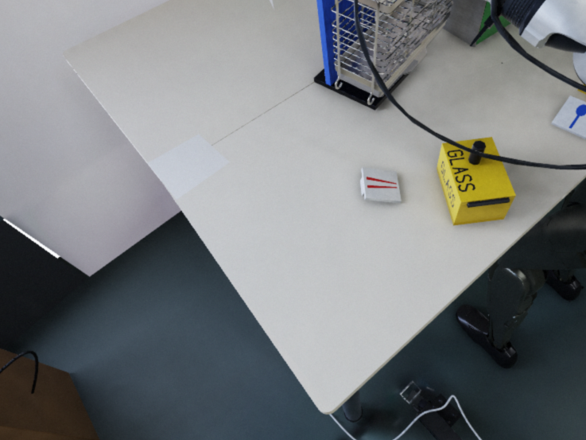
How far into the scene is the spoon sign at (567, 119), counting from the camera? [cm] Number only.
55.6
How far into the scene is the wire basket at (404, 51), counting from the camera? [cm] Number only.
53.8
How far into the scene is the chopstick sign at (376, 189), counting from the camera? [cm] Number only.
53.6
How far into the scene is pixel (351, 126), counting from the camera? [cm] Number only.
62.3
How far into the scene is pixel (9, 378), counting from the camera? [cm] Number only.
102.3
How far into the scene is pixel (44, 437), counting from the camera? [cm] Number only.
100.6
